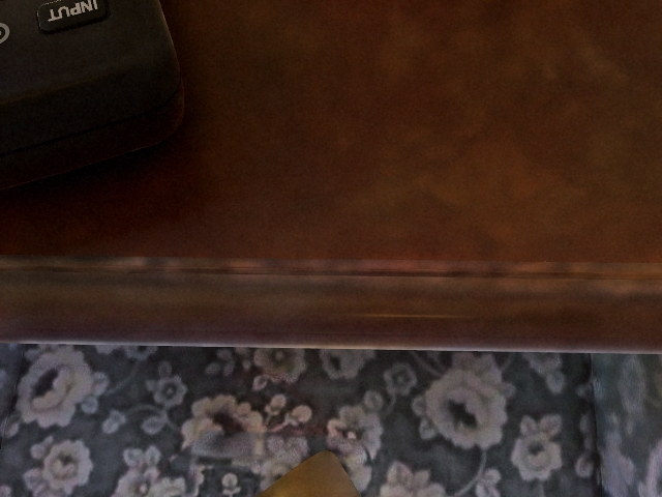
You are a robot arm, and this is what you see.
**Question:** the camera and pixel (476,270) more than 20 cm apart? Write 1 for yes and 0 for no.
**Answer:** 0

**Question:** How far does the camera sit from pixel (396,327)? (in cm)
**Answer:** About 11.4 cm

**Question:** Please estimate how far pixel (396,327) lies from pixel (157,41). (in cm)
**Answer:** About 5.3 cm

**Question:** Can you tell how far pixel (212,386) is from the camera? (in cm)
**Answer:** About 19.4 cm

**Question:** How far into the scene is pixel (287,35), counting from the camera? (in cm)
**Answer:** About 13.1 cm

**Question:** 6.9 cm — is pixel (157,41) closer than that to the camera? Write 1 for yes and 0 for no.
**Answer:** 0

